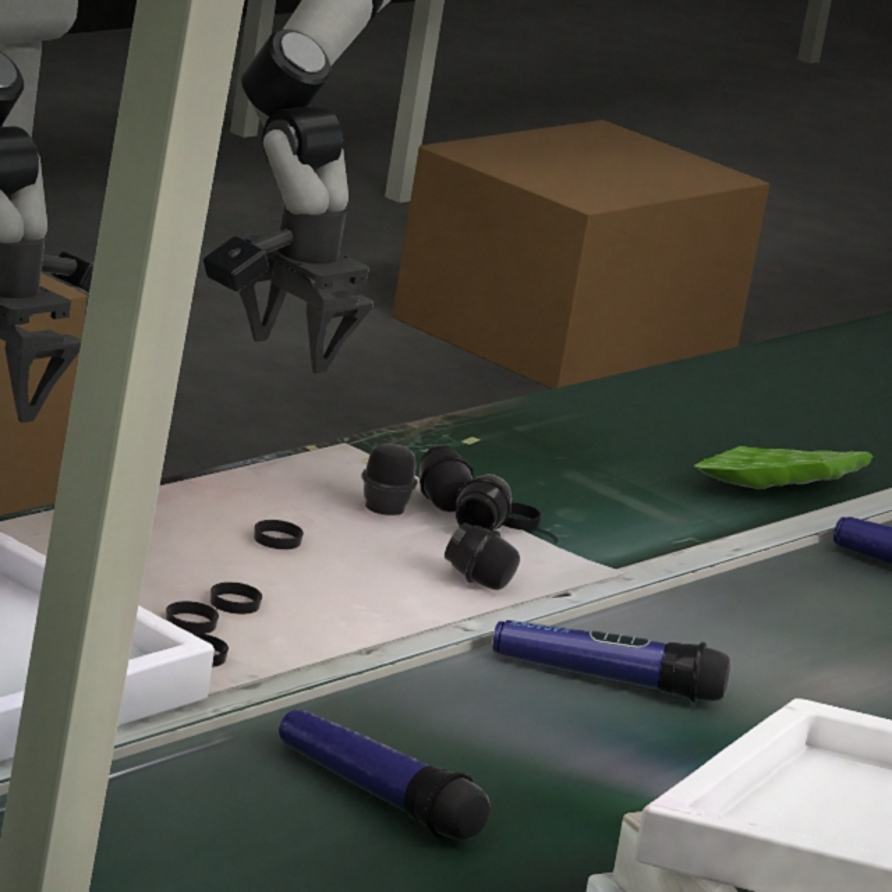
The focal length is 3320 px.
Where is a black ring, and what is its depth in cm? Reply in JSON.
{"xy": [293, 544], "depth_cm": 293.0}
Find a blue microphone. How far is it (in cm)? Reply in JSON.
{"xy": [358, 757], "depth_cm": 252.3}
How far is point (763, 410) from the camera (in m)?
3.492
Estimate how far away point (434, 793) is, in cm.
246.3
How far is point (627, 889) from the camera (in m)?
2.247
